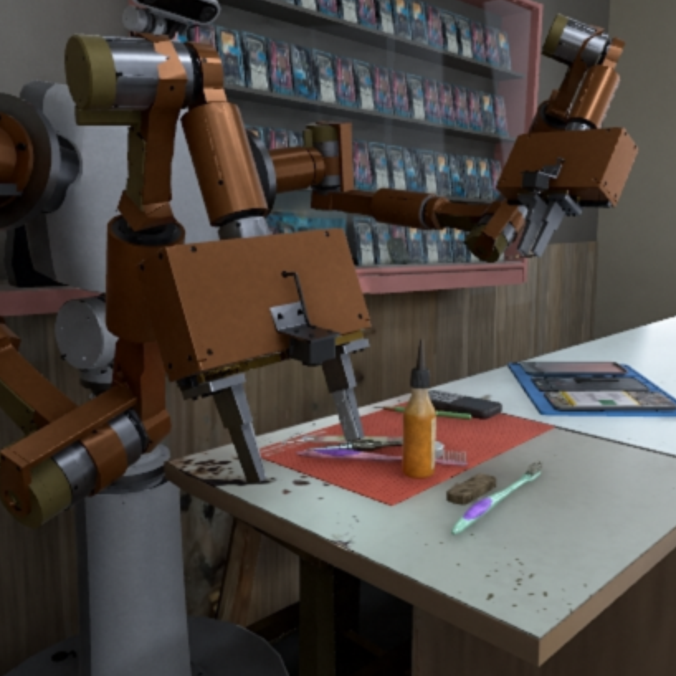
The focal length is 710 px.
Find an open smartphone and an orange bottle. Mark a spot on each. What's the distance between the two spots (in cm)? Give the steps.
Open smartphone: at (658, 404), depth ~ 92.6 cm
Orange bottle: at (417, 468), depth ~ 68.1 cm
Difference in the image plane ~ 31.7 cm
Depth difference = 92.6 - 68.1 = 24.5 cm
Total distance = sqrt(difference in the image plane**2 + depth difference**2) = sqrt(31.7**2 + 24.5**2) = 40.1 cm
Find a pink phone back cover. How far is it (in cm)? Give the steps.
Pixel: (549, 369)
Edges: (522, 368), (622, 368)
Apparent span = 622 - 522 = 100 px
Physical span ~ 16.0 cm
Distance from the camera = focal length * physical span / apparent span = 710 * 16.0 / 100 = 113.6 cm
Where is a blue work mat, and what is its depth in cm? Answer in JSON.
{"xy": [537, 402], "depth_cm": 95.4}
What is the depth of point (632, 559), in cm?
54.2
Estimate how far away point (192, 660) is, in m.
1.363
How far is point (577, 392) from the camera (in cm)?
98.0
